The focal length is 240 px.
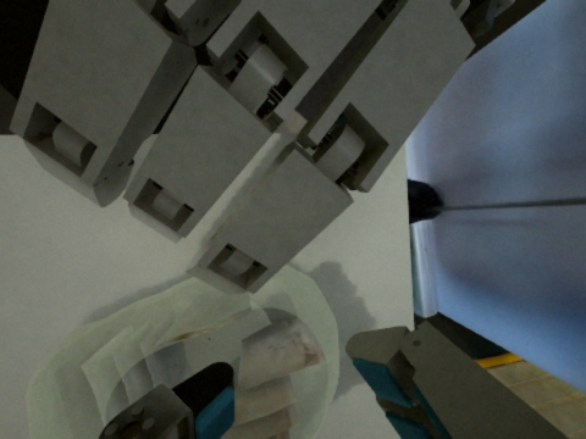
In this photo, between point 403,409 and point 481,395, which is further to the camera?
point 403,409

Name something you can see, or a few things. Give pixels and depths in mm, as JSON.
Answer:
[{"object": "white tea bag", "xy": [221, 322], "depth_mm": 123}]

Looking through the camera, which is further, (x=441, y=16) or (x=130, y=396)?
(x=130, y=396)

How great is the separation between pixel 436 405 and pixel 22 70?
796 mm

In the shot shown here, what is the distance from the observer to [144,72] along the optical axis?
6.6cm

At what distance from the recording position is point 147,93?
2.75 inches

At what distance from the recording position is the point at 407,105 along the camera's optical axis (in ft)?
0.24

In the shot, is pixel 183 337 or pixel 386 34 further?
pixel 183 337

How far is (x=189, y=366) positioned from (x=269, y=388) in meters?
0.07

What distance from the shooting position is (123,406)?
13.5cm

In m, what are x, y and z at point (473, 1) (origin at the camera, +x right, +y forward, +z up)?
(0.064, 0.083, 0.078)

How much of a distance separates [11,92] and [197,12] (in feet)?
2.32

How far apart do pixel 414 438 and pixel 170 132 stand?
0.16m

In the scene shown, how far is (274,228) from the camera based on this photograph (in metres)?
0.08

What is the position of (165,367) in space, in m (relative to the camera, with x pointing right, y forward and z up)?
(-0.071, 0.135, -0.082)

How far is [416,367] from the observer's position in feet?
0.28

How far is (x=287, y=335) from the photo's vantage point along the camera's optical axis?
6.08 inches

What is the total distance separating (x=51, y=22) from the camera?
62 millimetres
